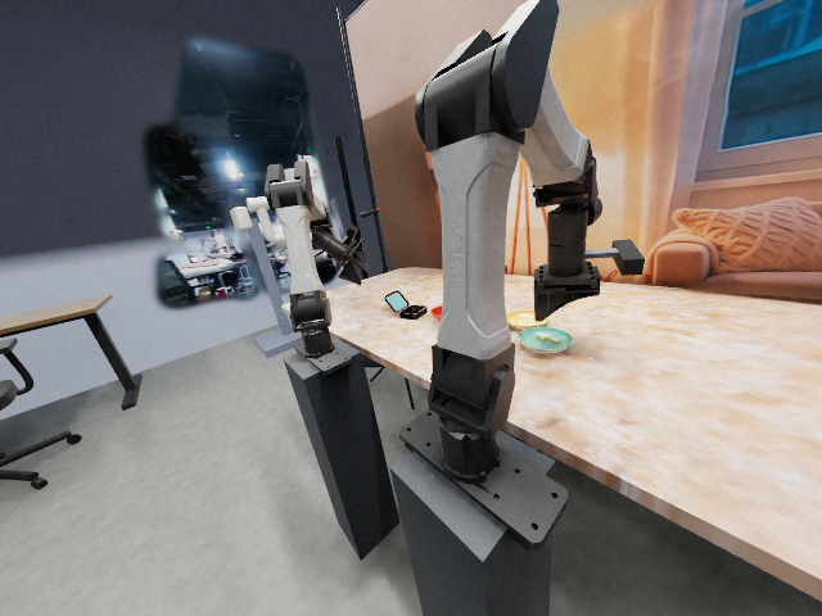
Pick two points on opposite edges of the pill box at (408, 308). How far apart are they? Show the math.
Real span ≈ 12.9 cm
Edges: (384, 296), (421, 316)
Span in the image = √((421 − 384)² + (316 − 296)²) = 42 px
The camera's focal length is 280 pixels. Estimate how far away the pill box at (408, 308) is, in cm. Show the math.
Distance from the camera = focal length × real span ÷ span in the image = 280 × 12.9 ÷ 42 = 86.0 cm
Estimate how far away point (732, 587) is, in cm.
72.8
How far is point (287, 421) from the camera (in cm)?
160.4
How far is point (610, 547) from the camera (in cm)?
84.3
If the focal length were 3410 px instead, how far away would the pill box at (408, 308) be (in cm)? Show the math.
Distance from the camera = focal length × real span ÷ span in the image = 3410 × 12.9 ÷ 42 = 1047.4 cm
